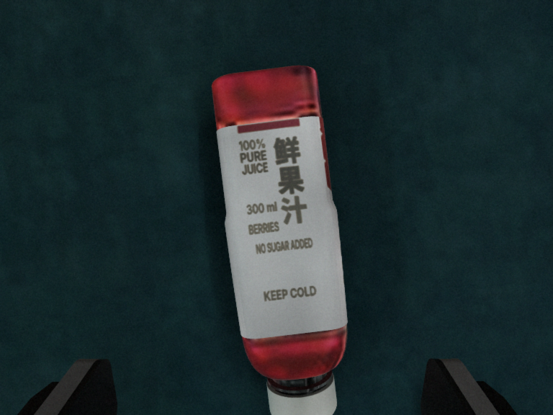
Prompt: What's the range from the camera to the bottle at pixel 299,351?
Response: Around 17.3 cm

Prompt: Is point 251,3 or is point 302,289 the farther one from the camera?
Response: Point 251,3

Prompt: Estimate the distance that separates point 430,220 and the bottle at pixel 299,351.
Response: Around 12.4 cm

